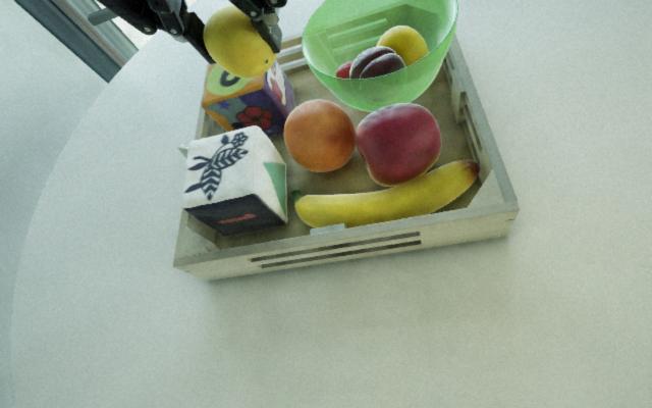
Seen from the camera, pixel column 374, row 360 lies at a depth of 28cm.
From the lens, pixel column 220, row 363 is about 31cm away.
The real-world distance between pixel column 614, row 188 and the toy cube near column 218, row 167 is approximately 35cm.
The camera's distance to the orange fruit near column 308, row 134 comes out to 31cm.
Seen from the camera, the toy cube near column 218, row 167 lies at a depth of 31cm.
